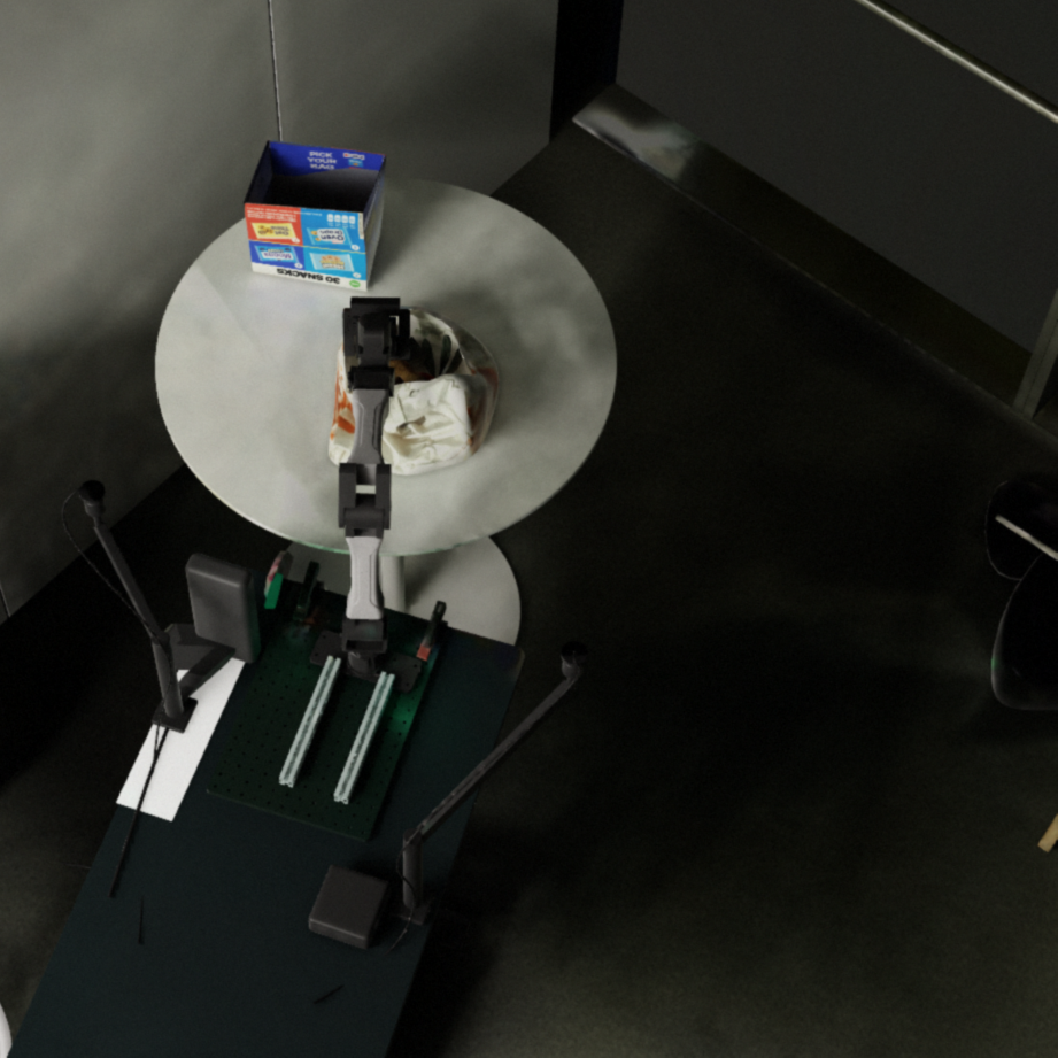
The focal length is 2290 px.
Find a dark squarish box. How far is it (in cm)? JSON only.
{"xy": [345, 901], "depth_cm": 394.7}
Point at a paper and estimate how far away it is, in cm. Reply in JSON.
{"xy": [162, 787], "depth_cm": 411.0}
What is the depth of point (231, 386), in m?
4.485
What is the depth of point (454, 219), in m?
4.724
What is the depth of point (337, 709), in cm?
419.0
